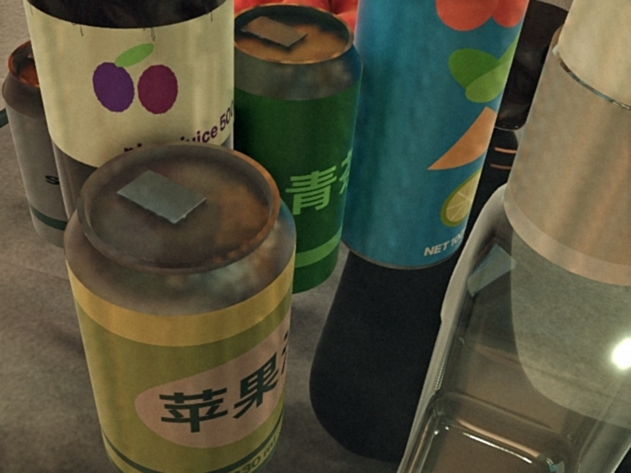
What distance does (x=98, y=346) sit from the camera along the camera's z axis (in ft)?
0.70

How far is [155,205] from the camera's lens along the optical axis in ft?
0.69

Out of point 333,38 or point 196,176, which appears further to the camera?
point 333,38

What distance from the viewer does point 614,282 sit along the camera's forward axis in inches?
6.51

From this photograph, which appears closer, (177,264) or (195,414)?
(177,264)

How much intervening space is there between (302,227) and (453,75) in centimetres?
8.5

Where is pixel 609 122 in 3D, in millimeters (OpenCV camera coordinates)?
(57, -22, 144)

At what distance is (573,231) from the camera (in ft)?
0.53

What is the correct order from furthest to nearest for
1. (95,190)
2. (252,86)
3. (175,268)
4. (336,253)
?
(336,253), (252,86), (95,190), (175,268)

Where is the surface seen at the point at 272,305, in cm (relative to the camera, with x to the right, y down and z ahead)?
(-1.2, 1.9, 21.1)

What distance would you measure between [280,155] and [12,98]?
114 millimetres

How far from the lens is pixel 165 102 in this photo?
227mm

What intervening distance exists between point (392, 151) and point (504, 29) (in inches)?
2.63

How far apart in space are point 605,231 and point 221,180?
11.2cm

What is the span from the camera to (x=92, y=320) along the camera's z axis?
0.21 meters

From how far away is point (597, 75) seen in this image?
0.472ft

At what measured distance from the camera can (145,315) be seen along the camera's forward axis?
0.633ft
